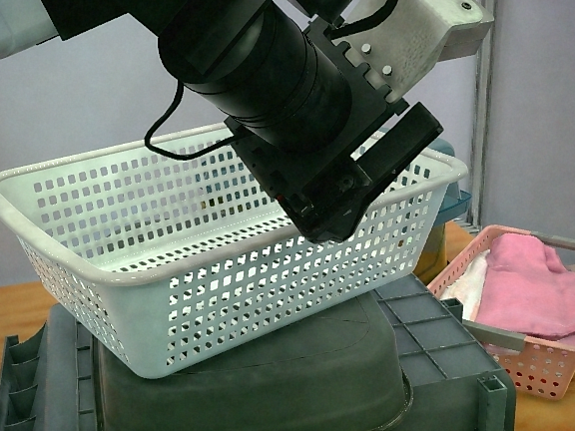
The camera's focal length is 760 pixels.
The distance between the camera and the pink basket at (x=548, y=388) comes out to 870 millimetres.
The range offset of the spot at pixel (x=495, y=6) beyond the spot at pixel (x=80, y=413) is 669 millimetres.
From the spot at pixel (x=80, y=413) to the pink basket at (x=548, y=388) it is 531 millimetres.
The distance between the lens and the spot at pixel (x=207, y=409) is 540 millimetres.
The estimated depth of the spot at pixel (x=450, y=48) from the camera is 416 millimetres.
